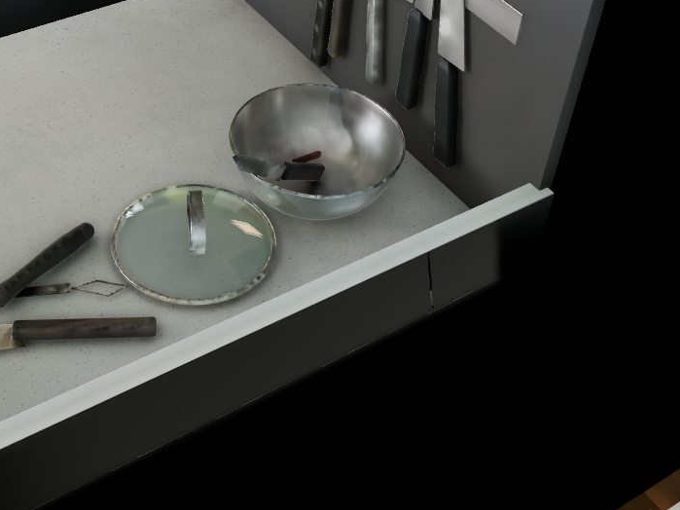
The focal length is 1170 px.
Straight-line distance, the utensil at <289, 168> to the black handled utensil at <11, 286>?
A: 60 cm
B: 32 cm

B

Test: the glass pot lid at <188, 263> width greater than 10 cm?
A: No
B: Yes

B

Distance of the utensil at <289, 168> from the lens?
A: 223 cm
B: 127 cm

B

